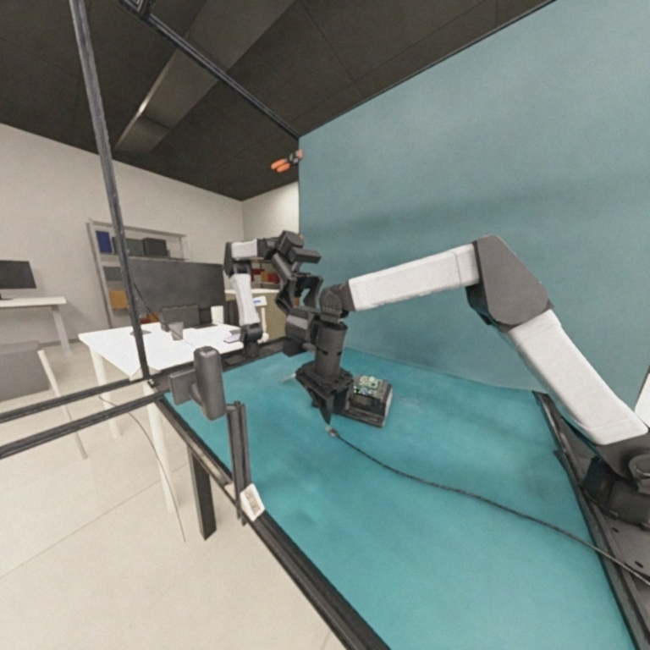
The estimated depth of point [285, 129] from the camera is 938 mm.
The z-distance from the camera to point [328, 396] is 394 mm.
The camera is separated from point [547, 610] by 215 mm.
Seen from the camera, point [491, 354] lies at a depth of 685 mm.
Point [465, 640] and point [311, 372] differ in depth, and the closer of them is point [465, 640].
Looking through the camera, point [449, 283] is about 301 mm away.
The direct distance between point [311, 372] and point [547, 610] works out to 389 mm.
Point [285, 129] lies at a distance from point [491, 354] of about 1269 mm.
